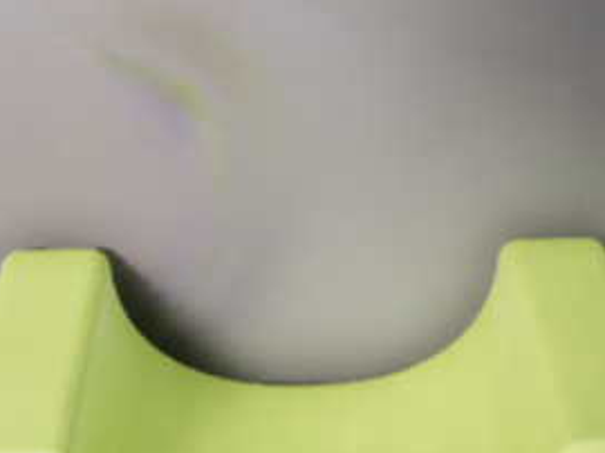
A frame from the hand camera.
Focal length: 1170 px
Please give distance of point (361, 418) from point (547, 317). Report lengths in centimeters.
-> 2.5 cm
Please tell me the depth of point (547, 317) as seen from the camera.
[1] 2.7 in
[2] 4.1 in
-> 2
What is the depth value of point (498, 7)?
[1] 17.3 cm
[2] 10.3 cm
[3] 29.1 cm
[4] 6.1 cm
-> 2
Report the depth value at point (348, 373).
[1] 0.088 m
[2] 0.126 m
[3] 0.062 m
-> 2
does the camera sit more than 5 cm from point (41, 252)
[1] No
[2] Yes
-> 2
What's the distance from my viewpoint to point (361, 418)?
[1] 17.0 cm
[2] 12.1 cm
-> 2
